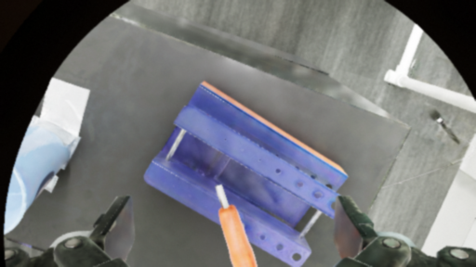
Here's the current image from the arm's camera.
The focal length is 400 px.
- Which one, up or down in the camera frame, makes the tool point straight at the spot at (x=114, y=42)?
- Up.
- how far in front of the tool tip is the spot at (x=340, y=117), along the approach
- Approx. 279mm.
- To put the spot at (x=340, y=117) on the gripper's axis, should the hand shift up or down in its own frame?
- Down.
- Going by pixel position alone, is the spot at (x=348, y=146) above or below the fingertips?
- Above.
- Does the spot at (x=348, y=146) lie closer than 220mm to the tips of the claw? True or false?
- False.
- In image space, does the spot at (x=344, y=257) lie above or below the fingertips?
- Below.
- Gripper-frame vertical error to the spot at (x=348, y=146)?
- Down 60mm.
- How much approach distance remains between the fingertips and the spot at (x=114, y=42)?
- Approx. 286mm.
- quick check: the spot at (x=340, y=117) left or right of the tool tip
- Right.
